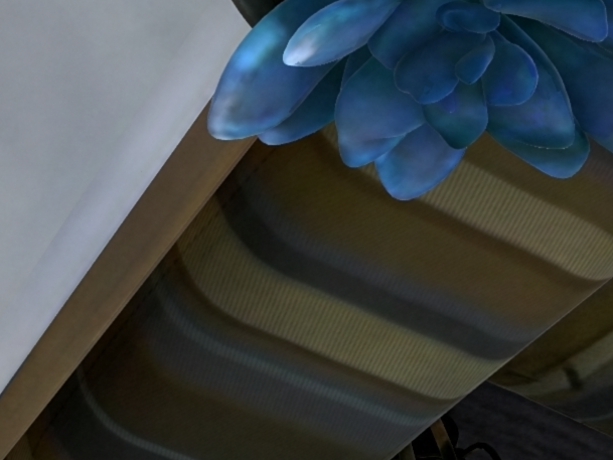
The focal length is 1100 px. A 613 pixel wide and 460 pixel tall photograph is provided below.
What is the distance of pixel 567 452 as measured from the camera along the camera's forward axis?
1.412m

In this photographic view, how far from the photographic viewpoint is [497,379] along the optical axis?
0.667 m

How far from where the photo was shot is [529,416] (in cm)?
136.5

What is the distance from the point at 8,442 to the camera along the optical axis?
339mm

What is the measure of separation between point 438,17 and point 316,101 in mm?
24

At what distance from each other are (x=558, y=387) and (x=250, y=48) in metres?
0.571

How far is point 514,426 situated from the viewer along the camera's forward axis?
4.525 ft

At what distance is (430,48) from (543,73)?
0.016 meters

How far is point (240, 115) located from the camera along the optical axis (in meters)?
0.124

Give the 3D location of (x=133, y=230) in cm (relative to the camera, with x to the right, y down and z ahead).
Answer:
(-4.3, 0.0, 27.5)

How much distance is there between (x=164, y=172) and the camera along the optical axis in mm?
263

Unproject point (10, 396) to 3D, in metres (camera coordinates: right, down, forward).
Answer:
(-0.085, 0.048, 0.321)

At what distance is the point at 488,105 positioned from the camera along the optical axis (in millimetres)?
130

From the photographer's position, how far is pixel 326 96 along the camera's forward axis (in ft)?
0.438

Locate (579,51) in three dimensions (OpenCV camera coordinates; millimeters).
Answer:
(32, -21, 129)

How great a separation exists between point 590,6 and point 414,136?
0.037 metres
